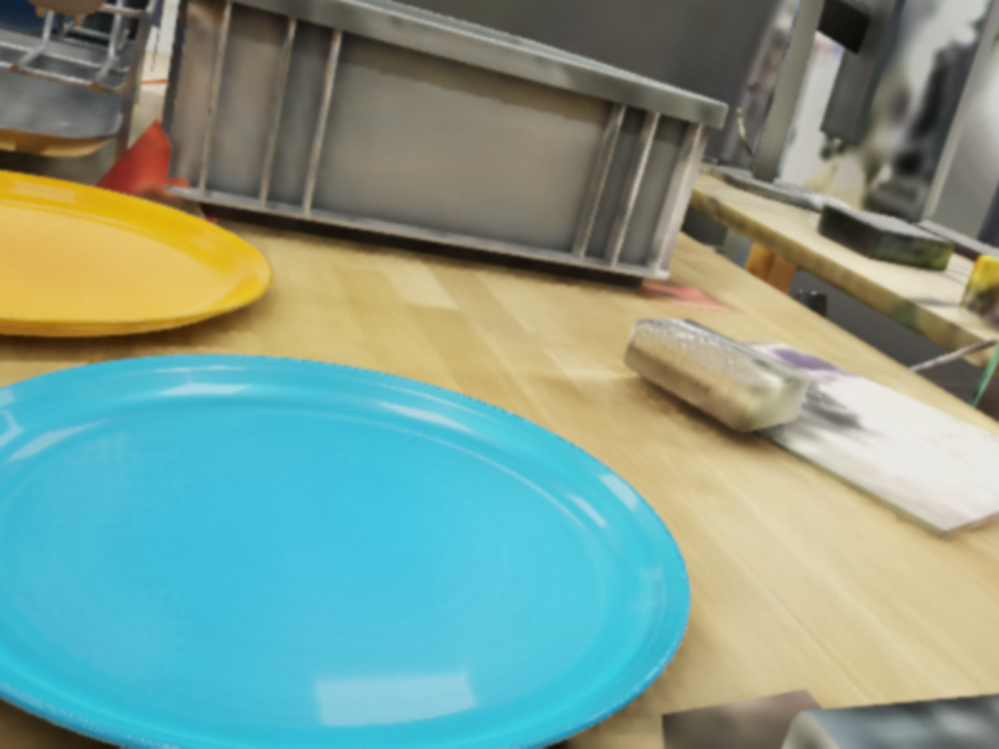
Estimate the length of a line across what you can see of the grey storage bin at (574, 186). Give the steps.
Real span: about 27.8 cm
Edges: (168, 71), (683, 217)
Span in the image = sqrt((683 - 168)^2 + (217 - 71)^2) = 535 px
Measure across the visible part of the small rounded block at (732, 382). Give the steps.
Real span: about 7.8 cm
Edges: (629, 336), (799, 413)
Span in the image = sqrt((799 - 629)^2 + (413 - 336)^2) = 187 px
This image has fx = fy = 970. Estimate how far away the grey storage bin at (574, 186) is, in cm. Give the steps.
Depth = focal length * real span / span in the image = 970 * 27.8 / 535 = 50.4 cm
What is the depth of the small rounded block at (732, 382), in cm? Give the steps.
Depth = focal length * real span / span in the image = 970 * 7.8 / 187 = 40.5 cm
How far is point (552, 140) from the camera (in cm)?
53.7
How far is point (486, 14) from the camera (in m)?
1.593
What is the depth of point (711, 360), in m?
0.386
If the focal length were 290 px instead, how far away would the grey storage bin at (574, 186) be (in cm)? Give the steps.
Depth = focal length * real span / span in the image = 290 * 27.8 / 535 = 15.1 cm
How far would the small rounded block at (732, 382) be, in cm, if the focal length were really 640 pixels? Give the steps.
Depth = focal length * real span / span in the image = 640 * 7.8 / 187 = 26.7 cm
